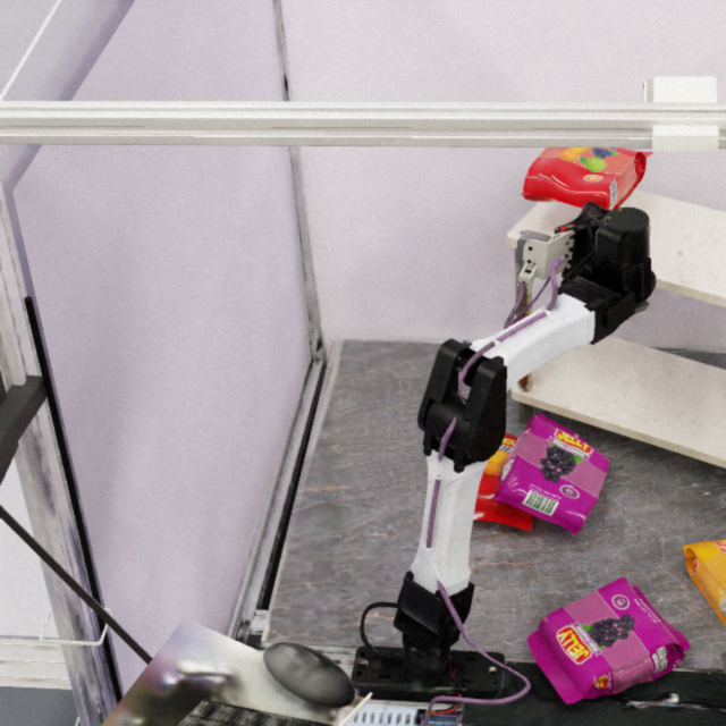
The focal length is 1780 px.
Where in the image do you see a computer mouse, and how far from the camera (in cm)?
(311,668), 188.5 cm

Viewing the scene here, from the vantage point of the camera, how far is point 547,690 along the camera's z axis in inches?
91.96

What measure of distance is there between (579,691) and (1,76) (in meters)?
1.315

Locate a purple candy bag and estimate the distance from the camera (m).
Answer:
[605, 656], 2.305 m

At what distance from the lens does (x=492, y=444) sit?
216.0 cm

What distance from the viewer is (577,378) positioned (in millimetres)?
2757

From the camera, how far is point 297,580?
2.539 metres

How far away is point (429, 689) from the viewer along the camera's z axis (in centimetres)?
231.6

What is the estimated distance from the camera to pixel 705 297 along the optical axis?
7.981 feet

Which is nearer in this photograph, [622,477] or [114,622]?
[114,622]

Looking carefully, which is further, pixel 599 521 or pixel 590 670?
pixel 599 521

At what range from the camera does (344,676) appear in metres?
1.895

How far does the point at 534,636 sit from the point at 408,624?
0.184 metres

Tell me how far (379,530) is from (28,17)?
37.36 inches

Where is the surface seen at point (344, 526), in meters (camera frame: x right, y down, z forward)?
(-0.028, 0.242, 2.622)

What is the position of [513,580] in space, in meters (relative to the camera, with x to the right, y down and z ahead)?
(0.212, 0.307, 2.506)

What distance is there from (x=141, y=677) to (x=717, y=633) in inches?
35.02

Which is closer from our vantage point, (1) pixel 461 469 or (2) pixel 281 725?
(2) pixel 281 725

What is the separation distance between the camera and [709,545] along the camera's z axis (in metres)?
2.453
